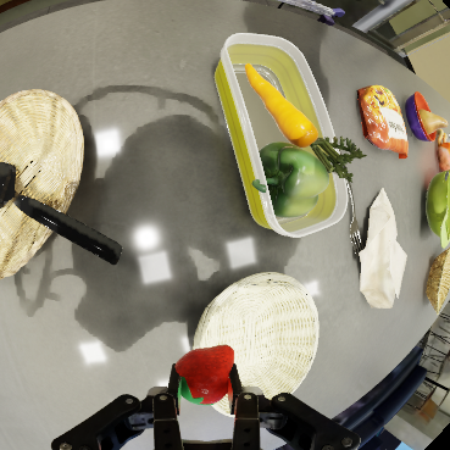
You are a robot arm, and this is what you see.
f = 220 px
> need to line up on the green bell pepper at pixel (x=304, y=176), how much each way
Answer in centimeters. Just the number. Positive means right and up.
+9.5, +15.7
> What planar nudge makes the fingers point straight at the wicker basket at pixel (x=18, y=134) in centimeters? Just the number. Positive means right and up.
-21.5, +21.4
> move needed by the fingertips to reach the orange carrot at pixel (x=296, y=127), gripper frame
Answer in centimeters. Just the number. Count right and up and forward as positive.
+10.6, +22.0, +6.8
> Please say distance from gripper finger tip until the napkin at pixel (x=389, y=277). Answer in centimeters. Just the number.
39.7
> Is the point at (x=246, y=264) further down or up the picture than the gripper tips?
up
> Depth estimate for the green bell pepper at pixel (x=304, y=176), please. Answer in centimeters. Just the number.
19.3
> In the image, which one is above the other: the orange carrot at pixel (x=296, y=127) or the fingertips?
the orange carrot at pixel (x=296, y=127)
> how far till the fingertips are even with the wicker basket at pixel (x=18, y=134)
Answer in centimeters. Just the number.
3.9
